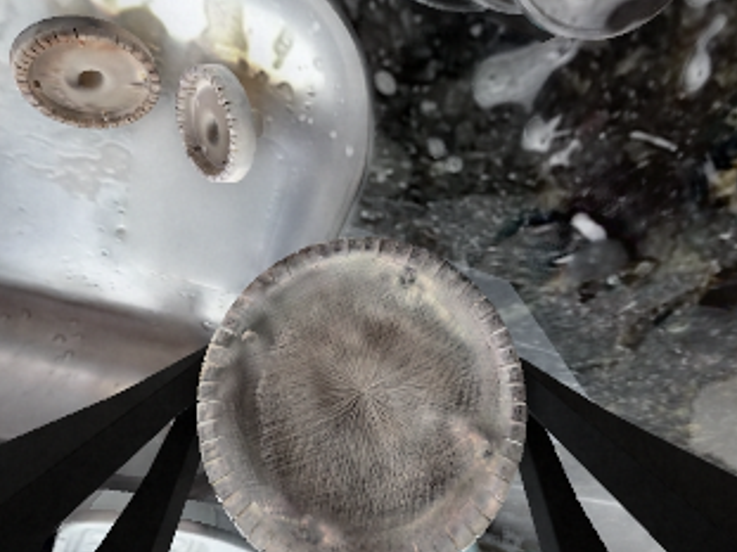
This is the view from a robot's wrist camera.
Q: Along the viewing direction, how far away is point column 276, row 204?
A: approximately 28.6 cm
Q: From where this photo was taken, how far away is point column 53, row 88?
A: approximately 20.7 cm
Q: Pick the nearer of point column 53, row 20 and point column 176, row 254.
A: point column 53, row 20
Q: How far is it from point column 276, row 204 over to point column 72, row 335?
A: approximately 21.9 cm
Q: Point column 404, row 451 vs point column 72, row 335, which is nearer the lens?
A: point column 404, row 451
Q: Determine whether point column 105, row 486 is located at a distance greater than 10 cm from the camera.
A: yes
